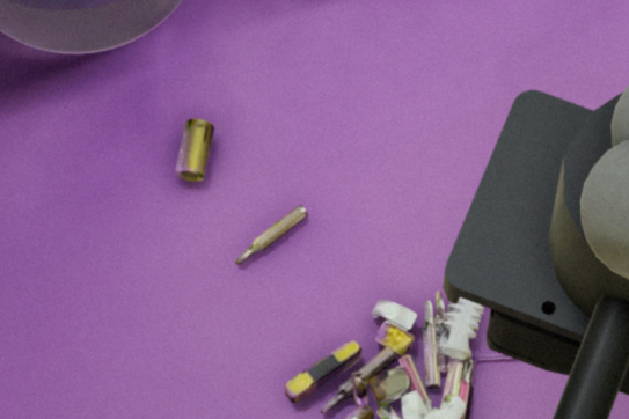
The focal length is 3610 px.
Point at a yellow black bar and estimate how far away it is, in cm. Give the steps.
Location: (312, 379)
Edges: (286, 396), (360, 346)
Size in the image = √((360 − 286)² + (396 − 346)²) = 89 px
Real size ≈ 2.9 cm
Distance from the camera = focal length × real size / size in the image = 3610 × 2.9 / 89 = 117.6 cm
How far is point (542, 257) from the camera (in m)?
1.006
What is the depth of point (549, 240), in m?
1.007
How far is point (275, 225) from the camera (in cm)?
118.8
